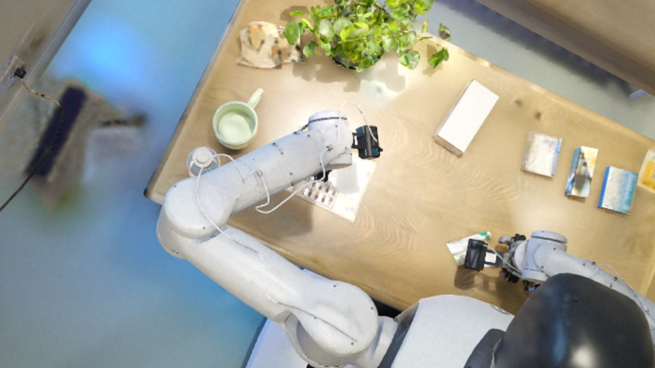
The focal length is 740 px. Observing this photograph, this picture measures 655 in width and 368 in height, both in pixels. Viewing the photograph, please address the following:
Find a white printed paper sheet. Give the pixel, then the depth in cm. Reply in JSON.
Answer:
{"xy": [349, 208], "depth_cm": 176.4}

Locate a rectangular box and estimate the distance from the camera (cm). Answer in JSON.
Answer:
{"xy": [585, 173], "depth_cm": 179.0}

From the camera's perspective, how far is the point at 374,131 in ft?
5.041

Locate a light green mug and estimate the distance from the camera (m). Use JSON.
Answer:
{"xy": [232, 126], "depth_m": 1.751}

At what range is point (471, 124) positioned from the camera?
176.4cm

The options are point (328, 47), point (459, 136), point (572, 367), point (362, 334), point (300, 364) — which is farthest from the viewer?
point (300, 364)

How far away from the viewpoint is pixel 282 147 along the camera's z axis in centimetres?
126.4

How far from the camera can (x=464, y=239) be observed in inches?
69.95

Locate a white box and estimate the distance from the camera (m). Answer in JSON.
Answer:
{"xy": [461, 137], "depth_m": 1.759}

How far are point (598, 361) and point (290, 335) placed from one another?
1.677 feet

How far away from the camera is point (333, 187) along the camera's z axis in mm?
1762

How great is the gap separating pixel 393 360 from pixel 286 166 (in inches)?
14.42

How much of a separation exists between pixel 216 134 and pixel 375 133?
37.3 centimetres

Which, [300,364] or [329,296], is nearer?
[329,296]

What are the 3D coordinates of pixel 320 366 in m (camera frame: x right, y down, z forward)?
(-0.010, 0.289, 1.180)

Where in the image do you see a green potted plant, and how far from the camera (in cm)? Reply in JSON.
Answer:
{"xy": [361, 21], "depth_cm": 161.7}

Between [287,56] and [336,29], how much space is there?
0.735 ft

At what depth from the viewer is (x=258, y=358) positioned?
6.758ft

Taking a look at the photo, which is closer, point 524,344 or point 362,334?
point 524,344

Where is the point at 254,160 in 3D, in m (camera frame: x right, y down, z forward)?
(-0.123, -0.040, 1.247)

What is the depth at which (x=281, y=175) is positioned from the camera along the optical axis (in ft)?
4.118

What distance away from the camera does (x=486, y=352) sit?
109.5cm
